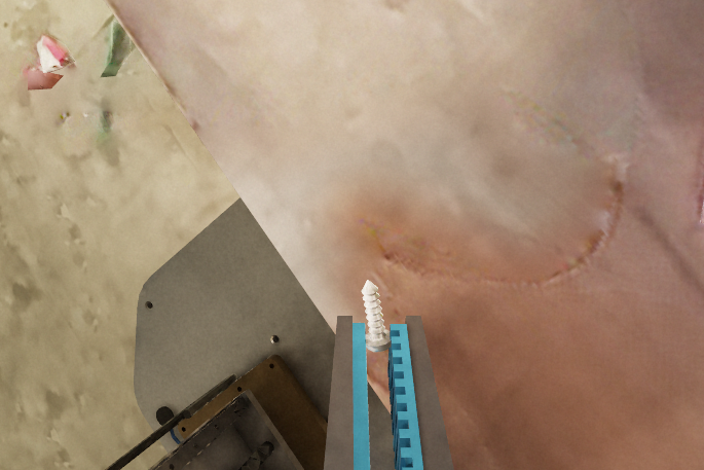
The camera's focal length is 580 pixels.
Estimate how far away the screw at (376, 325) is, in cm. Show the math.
Physical size ≈ 1.6 cm
Edges: (373, 283), (378, 351)
Size in the image = √((378 - 373)² + (351 - 283)²) = 68 px
Depth = focal length · physical size / size in the image = 580 · 1.6 / 68 = 13.6 cm
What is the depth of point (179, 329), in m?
0.79
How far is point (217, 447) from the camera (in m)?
0.67
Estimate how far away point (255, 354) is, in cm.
75.4
